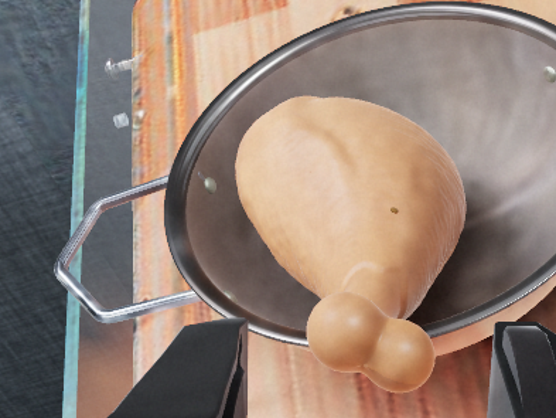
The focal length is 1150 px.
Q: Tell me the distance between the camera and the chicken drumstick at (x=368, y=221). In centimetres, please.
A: Approximately 21.6 cm.
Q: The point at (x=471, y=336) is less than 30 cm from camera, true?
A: yep
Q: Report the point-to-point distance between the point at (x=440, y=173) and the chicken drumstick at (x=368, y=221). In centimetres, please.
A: About 2.6 cm.
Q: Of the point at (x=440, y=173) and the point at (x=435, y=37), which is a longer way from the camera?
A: The more distant is the point at (x=435, y=37).
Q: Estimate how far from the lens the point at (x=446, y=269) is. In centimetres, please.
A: I'd estimate 25.5 cm.
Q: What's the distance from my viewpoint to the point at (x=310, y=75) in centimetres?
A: Around 27.8 cm.
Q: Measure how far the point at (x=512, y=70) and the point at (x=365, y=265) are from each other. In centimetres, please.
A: I'd say 8.0 cm.
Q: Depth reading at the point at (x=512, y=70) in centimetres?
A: Depth: 26.4 cm.
